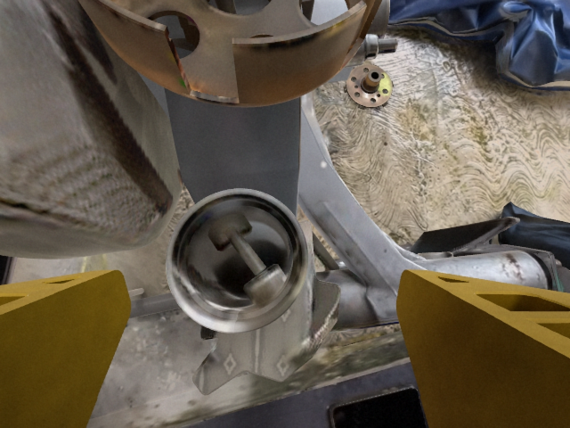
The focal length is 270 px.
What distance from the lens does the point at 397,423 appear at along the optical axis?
0.429 m

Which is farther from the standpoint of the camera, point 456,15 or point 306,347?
point 456,15

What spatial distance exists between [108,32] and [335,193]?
0.177 metres

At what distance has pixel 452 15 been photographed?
1.749 ft

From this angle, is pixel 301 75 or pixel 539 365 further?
pixel 301 75

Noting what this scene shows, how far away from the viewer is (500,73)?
22.34 inches

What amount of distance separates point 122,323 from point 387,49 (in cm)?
29.5

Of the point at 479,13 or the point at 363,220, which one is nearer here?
the point at 363,220

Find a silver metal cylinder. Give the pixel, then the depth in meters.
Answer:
(227, 255), 0.175 meters

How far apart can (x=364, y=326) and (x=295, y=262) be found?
0.484ft

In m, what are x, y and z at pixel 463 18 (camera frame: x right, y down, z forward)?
(0.347, -0.380, 0.534)

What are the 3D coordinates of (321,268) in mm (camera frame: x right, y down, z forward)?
(36, 53, 265)

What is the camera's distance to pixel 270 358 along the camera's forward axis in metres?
0.173

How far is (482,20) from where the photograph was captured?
527mm

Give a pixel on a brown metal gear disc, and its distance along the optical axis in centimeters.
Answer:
(374, 78), 54.4 centimeters

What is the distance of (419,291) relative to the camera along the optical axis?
2.51 inches

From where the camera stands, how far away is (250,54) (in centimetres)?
6.9

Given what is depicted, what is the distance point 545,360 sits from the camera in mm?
32

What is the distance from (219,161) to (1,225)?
0.086 meters
